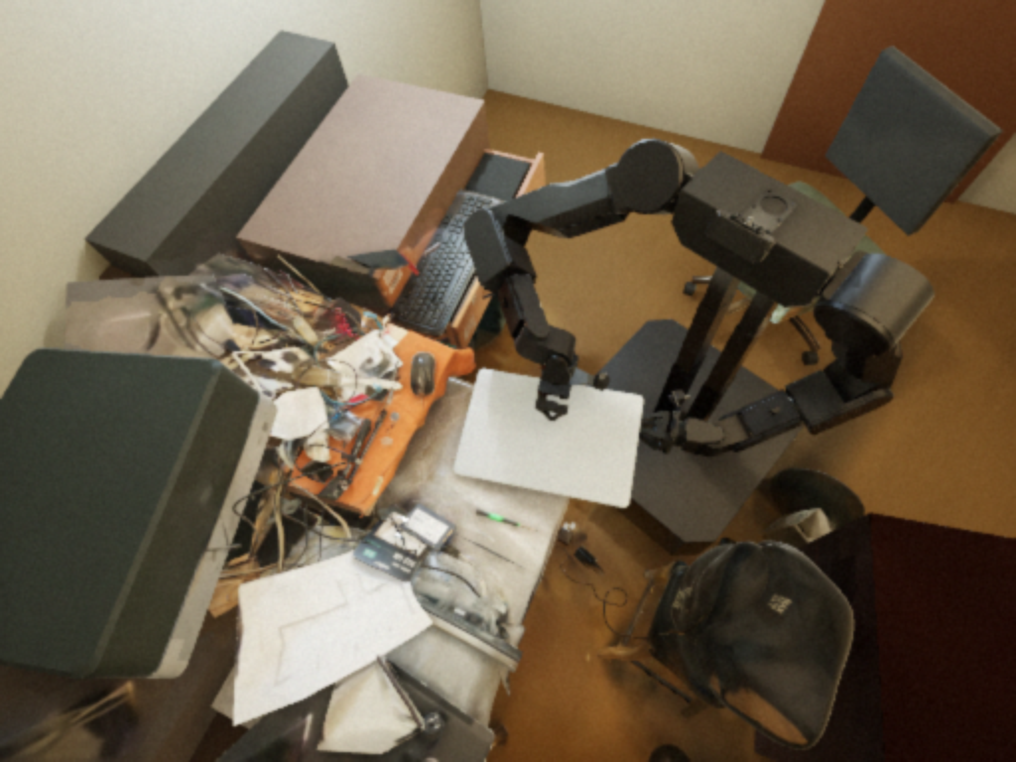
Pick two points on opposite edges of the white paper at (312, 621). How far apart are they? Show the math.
True size ~ 20.6 cm
Opposite edges: (293, 569), (335, 680)
Apparent size = sqrt((335 - 293)**2 + (680 - 569)**2) = 119 px
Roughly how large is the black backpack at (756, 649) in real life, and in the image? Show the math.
True size ~ 32.7 cm
Opposite edges: (714, 692), (829, 577)
Apparent size = sqrt((829 - 714)**2 + (692 - 577)**2) = 163 px
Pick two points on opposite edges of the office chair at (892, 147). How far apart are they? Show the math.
True size ~ 39.3 cm
Opposite edges: (847, 113), (950, 192)
Apparent size = sqrt((950 - 847)**2 + (192 - 113)**2) = 130 px
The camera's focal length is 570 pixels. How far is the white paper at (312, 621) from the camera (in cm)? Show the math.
Distance from the camera = focal length * true size / apparent size = 570 * 20.6 / 119 = 98.7 cm
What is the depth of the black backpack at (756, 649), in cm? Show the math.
Distance from the camera = focal length * true size / apparent size = 570 * 32.7 / 163 = 114.3 cm
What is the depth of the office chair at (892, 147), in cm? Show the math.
Distance from the camera = focal length * true size / apparent size = 570 * 39.3 / 130 = 172.3 cm
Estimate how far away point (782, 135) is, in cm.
251.5
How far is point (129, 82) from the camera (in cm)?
128.0
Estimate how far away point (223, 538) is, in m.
0.949
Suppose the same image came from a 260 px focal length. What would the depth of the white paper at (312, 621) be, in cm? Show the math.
Distance from the camera = focal length * true size / apparent size = 260 * 20.6 / 119 = 45.0 cm
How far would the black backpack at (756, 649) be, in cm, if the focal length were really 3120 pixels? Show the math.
Distance from the camera = focal length * true size / apparent size = 3120 * 32.7 / 163 = 625.9 cm
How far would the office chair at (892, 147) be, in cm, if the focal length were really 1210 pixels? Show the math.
Distance from the camera = focal length * true size / apparent size = 1210 * 39.3 / 130 = 365.8 cm
